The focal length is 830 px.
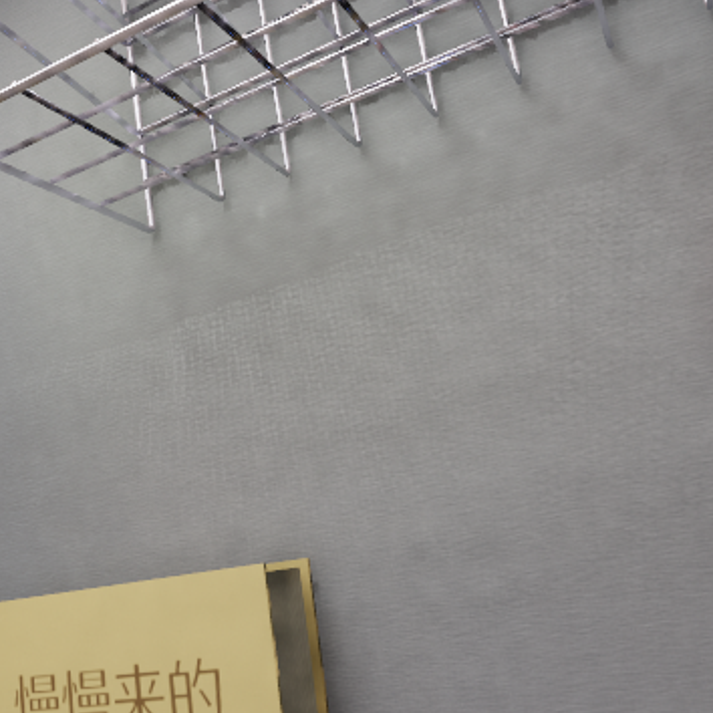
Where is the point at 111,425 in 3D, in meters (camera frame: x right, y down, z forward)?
(-0.096, 0.027, 0.321)

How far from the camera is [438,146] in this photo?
0.282 meters

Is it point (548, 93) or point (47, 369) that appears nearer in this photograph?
point (548, 93)

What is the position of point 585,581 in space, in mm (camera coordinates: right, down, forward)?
(66, 66, 239)

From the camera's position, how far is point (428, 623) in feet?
0.841

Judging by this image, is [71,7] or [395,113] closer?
[395,113]

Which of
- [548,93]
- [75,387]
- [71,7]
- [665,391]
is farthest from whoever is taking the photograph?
[71,7]

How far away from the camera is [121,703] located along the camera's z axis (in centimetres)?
26.2

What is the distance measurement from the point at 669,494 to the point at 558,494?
0.031 m

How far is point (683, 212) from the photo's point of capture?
0.246 m

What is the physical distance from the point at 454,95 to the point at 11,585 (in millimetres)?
254

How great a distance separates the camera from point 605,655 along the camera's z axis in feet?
0.767

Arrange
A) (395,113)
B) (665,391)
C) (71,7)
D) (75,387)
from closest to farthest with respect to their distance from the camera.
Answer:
(665,391) → (395,113) → (75,387) → (71,7)

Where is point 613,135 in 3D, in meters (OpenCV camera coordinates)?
(0.078, -0.067, 0.258)

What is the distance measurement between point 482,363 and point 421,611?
0.264 feet

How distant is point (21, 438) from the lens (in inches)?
13.37

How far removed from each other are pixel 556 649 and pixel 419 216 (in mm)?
144

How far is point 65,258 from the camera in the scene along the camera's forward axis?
0.345 meters

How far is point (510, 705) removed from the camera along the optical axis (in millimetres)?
242

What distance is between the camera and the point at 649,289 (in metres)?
0.246

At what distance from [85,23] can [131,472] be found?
0.643ft

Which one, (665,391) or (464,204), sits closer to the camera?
(665,391)

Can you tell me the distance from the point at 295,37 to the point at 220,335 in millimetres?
114
